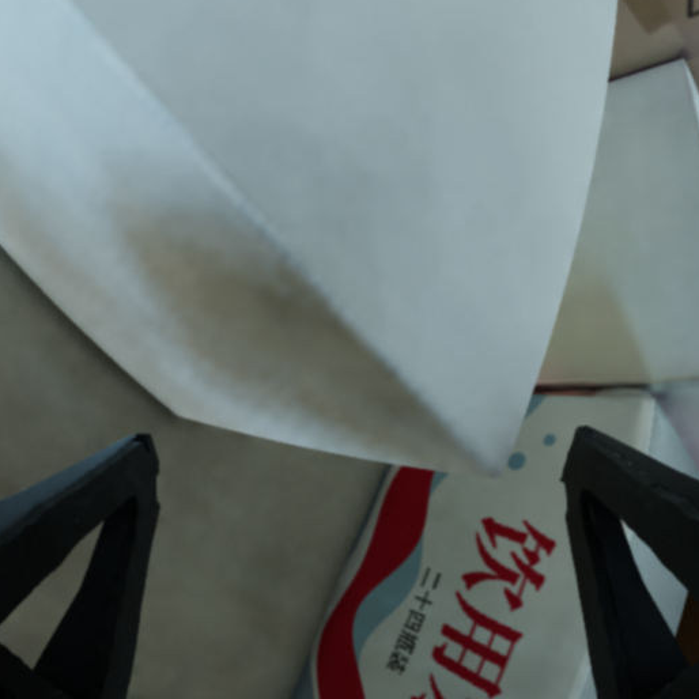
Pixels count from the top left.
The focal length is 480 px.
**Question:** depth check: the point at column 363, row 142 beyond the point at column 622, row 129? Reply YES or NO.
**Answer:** NO.

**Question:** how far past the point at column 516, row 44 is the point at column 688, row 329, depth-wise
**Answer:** Approximately 0.130m.

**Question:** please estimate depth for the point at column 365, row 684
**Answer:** Approximately 0.265m.

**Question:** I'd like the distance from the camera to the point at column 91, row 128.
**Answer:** Approximately 0.063m.

